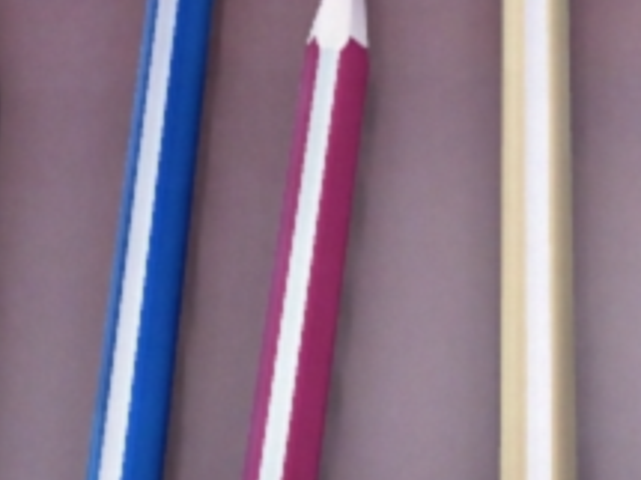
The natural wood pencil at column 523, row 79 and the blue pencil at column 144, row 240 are 4 cm apart.
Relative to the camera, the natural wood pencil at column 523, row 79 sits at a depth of 13 cm.
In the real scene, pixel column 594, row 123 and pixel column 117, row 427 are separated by 6 cm, point to point.
